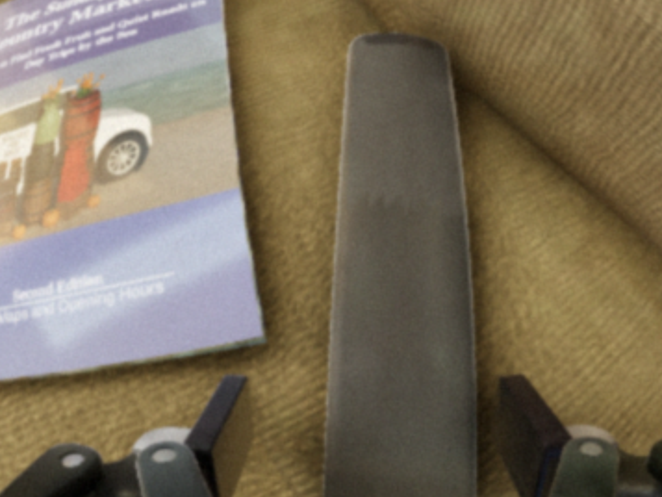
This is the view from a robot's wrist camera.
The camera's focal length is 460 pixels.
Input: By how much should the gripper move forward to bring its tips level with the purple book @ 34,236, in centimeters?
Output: 2.5
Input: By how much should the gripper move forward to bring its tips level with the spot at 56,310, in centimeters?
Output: 1.1
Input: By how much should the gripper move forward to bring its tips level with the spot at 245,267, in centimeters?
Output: 2.1
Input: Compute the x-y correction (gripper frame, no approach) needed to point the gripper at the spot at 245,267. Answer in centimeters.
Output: left 4.1, then up 3.5
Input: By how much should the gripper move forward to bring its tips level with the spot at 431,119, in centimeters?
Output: 4.9
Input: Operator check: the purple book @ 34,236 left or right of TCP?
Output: left
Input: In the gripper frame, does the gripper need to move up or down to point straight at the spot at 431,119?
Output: up
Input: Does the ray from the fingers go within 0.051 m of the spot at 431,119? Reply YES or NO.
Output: NO.
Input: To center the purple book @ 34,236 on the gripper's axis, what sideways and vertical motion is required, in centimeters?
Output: left 12.9, then up 4.4
